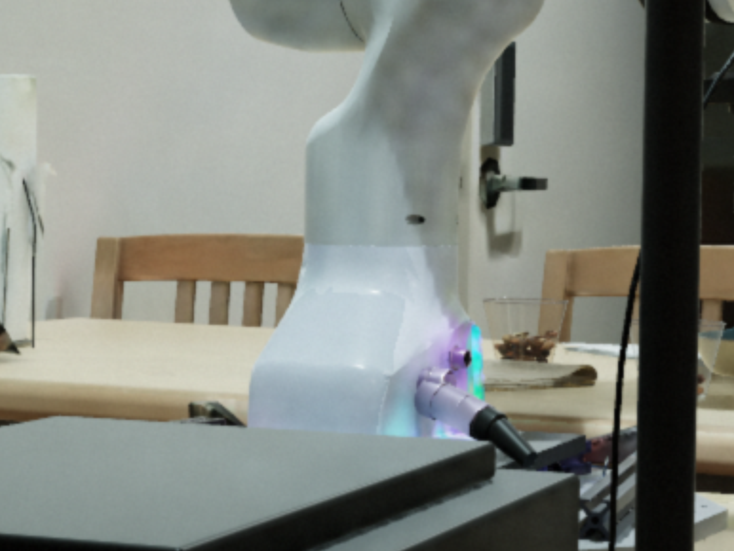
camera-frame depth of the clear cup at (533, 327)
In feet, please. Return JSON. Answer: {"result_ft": 7.4}
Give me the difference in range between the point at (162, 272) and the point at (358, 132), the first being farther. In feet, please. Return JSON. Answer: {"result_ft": 4.9}
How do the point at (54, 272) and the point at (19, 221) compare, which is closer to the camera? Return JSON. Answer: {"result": "point at (19, 221)"}
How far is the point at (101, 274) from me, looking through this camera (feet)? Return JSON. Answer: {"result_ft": 10.0}
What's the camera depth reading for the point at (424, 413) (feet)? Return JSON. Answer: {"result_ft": 5.1}
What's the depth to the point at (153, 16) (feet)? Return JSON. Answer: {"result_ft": 10.7}
